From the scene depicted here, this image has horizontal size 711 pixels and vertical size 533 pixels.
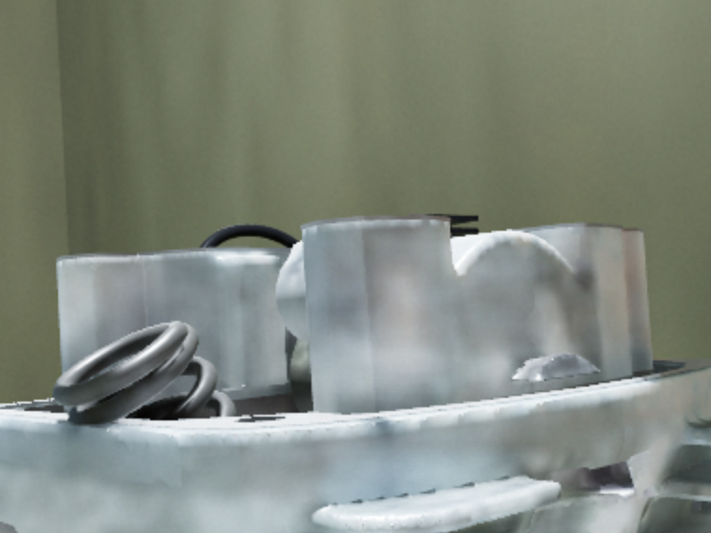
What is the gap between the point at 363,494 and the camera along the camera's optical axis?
0.391ft

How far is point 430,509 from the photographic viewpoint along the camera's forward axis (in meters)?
0.114

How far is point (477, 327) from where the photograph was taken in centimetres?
15.0

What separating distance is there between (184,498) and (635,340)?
0.340 feet

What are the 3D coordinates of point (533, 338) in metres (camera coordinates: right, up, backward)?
(0.029, -0.012, -0.158)

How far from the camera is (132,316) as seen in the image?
17.7 centimetres

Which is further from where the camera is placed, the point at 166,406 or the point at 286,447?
the point at 166,406

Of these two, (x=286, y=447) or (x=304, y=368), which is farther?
(x=304, y=368)

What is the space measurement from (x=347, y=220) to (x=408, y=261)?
1.0 centimetres

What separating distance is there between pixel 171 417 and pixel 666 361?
11.0 cm

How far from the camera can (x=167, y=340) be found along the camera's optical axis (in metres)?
0.140

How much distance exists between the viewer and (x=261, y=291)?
174mm

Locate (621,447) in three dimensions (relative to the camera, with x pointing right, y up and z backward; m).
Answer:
(0.040, -0.027, -0.145)

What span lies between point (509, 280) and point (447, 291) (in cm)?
1.6

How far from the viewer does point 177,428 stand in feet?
0.410

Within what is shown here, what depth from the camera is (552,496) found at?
125 millimetres

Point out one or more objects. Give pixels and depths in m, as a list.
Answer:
- dark valve spring (164,366): 0.139 m
- black curved tube (224,237): 1.332 m
